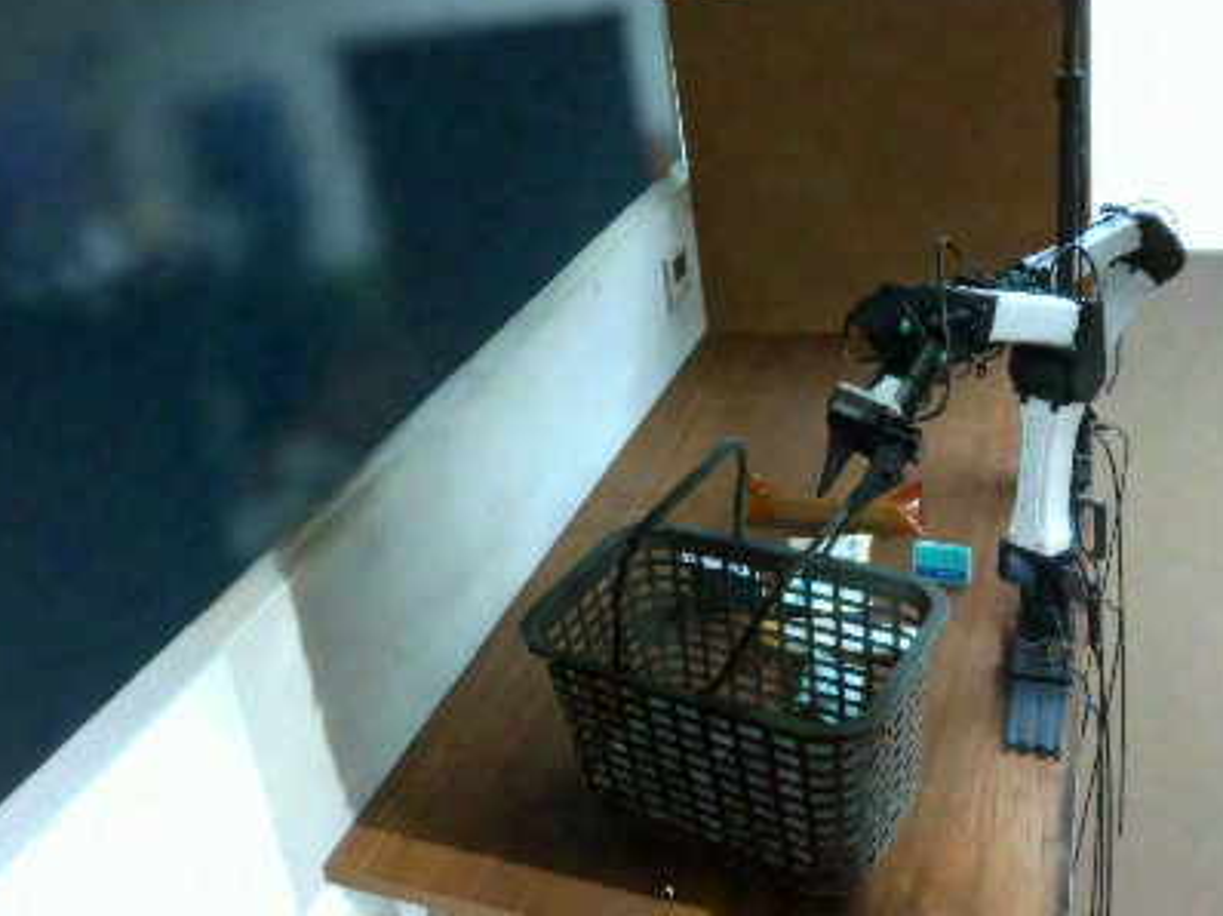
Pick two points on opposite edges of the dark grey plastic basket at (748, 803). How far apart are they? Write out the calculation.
Real span ≈ 45.0 cm
Opposite edges: (561, 578), (921, 735)
Span in pixels = √((921 - 561)² + (735 - 578)²) = 393 px
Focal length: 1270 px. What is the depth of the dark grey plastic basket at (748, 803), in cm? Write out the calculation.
Distance = focal length × real span / span in pixels = 1270 × 45.0 / 393 = 145.4 cm
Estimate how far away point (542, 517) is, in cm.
211.9
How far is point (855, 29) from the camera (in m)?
2.496
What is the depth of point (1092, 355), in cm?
151.6
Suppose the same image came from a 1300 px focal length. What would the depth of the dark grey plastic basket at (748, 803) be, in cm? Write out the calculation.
Distance = focal length × real span / span in pixels = 1300 × 45.0 / 393 = 148.9 cm
